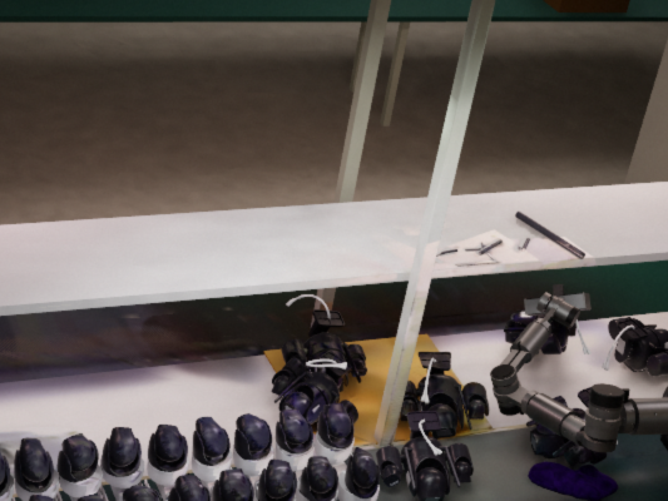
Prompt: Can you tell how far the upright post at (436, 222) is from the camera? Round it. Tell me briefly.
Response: 317 centimetres or so.

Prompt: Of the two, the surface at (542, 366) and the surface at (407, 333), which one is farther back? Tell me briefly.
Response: Probably the surface at (542, 366).

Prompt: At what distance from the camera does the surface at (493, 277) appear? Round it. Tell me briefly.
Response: Looks like 429 centimetres.

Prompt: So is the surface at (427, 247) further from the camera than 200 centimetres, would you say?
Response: Yes.

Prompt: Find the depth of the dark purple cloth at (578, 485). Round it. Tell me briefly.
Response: Somewhere near 342 centimetres.

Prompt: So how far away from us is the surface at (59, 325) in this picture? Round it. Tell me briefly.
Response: About 370 centimetres from the camera.

